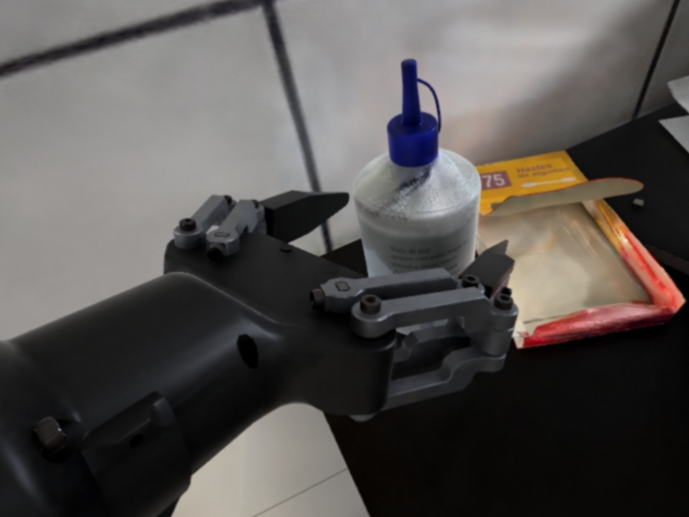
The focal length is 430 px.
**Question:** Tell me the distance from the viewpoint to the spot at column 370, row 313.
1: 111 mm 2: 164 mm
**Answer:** 1: 111 mm

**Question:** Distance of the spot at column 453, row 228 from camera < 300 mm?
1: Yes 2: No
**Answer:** 1: Yes

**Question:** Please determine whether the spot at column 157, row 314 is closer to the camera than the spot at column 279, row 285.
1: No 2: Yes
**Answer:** 2: Yes

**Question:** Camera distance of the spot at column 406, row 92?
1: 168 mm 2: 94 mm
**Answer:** 1: 168 mm

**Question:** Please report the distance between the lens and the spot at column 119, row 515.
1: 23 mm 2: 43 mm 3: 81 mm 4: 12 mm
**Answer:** 3: 81 mm

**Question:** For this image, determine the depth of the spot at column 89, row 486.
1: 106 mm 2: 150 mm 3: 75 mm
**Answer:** 3: 75 mm

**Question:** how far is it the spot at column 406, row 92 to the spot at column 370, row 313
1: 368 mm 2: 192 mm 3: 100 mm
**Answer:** 3: 100 mm

